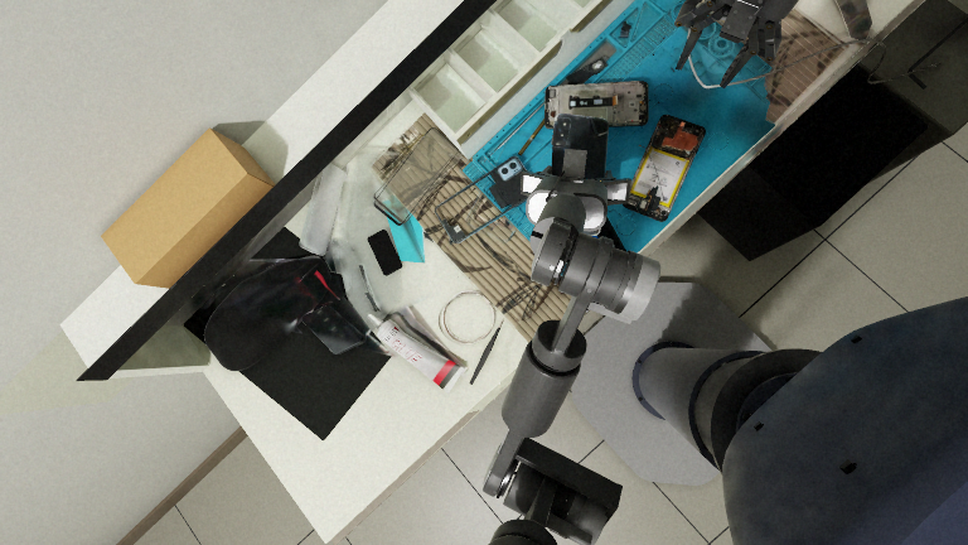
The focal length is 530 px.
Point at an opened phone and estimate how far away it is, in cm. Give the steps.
Position in the image: (668, 169)
Edges: (643, 157), (685, 176)
Size in the image = √((685 − 643)² + (176 − 157)²) = 46 px
Actual size ≈ 7.1 cm
Distance = focal length × actual size ÷ size in the image = 530 × 7.1 ÷ 46 = 81.8 cm
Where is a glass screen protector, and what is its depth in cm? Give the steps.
Position in the image: (406, 194)
Edges: (385, 215), (446, 137)
Size in the image = √((446 − 385)² + (215 − 137)²) = 99 px
Actual size ≈ 16.7 cm
Distance = focal length × actual size ÷ size in the image = 530 × 16.7 ÷ 99 = 89.4 cm
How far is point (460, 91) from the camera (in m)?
0.908
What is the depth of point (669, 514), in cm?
144.4
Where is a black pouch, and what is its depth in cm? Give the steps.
Position in the image: (279, 297)
Edges: (210, 351), (326, 263)
Size in the image = √((326 − 210)² + (351 − 263)²) = 146 px
Actual size ≈ 25.5 cm
Distance = focal length × actual size ÷ size in the image = 530 × 25.5 ÷ 146 = 92.6 cm
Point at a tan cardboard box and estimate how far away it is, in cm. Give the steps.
Position in the image: (182, 202)
Edges: (125, 271), (247, 151)
Size in the image = √((247 − 125)² + (271 − 151)²) = 171 px
Actual size ≈ 21.3 cm
Distance = focal length × actual size ÷ size in the image = 530 × 21.3 ÷ 171 = 66.0 cm
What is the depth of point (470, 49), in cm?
91.4
